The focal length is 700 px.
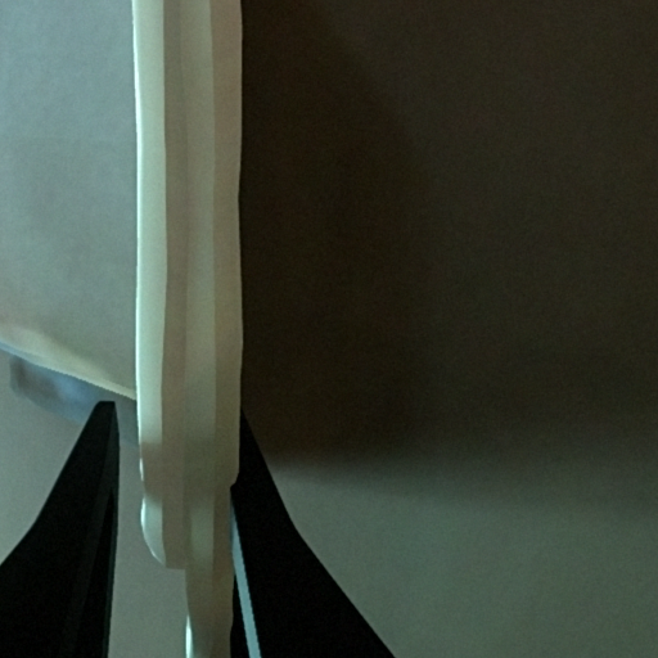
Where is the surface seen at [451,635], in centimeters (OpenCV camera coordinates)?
(3.1, 7.2, 15.4)

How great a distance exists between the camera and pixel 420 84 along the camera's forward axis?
127 mm

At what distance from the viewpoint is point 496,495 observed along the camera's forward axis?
0.139 metres

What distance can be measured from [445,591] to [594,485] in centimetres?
4.6

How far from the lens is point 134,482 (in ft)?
0.734

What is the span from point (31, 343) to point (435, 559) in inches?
5.11

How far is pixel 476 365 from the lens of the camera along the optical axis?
136mm

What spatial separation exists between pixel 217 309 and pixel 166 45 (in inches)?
1.39

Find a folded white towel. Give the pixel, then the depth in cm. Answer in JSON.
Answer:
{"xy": [142, 294], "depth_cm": 9.3}

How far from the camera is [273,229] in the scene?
0.524ft

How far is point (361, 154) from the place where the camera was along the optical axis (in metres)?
0.140

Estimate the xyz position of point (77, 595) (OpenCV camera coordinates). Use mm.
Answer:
(-30, 35, 82)

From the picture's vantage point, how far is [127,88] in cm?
16.0

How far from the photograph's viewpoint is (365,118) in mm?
137
